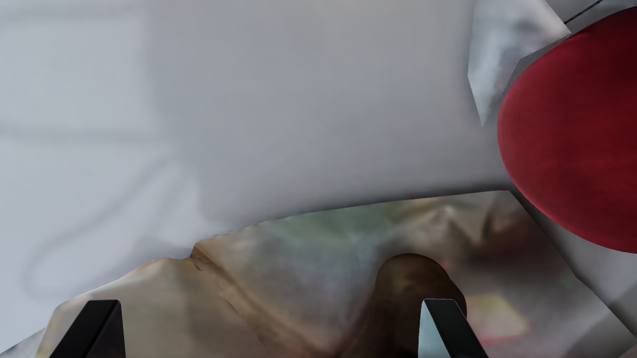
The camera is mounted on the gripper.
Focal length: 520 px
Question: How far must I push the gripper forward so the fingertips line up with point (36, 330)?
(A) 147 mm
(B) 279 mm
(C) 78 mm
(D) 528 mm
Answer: (A)

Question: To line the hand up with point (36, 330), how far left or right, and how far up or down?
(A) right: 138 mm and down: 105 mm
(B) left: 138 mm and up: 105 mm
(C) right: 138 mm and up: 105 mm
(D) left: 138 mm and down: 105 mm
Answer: (D)

